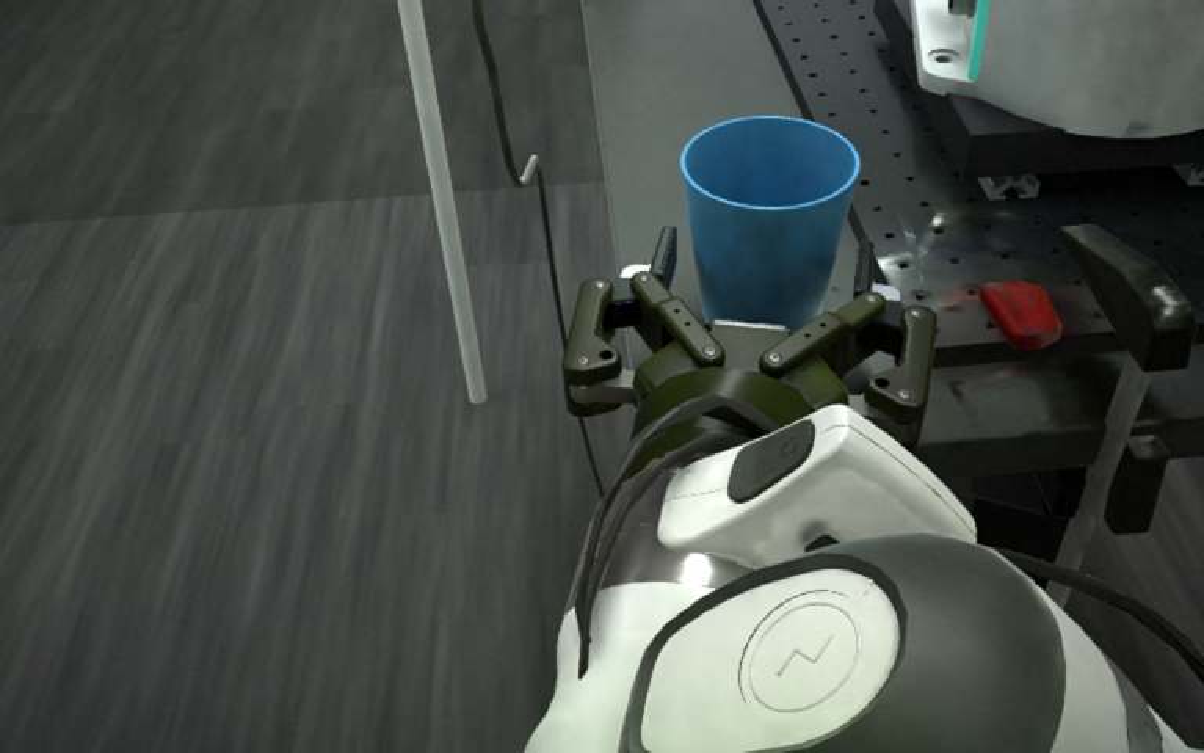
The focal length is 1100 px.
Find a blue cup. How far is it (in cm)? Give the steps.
Position in the image: (779, 247)
Edge pixels: (688, 213), (843, 230)
Size in pixels = √((843 - 688)² + (230 - 213)²) = 156 px
True size ≈ 6.7 cm
Distance = focal length · true size / size in pixels = 1100 · 6.7 / 156 = 47.2 cm
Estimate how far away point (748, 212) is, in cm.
45.2
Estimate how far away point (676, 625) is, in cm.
27.6
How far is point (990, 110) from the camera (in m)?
0.555
